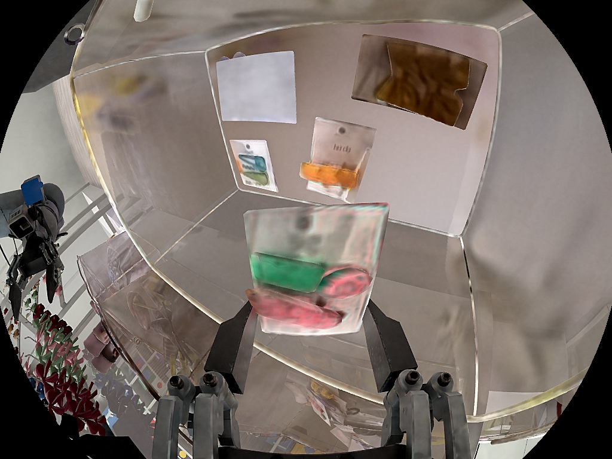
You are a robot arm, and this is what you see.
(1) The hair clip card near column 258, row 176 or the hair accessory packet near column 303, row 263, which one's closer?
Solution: hair accessory packet
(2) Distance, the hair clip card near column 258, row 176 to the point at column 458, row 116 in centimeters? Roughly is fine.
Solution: 23
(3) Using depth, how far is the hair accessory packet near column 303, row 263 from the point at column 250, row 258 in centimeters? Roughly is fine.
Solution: 2
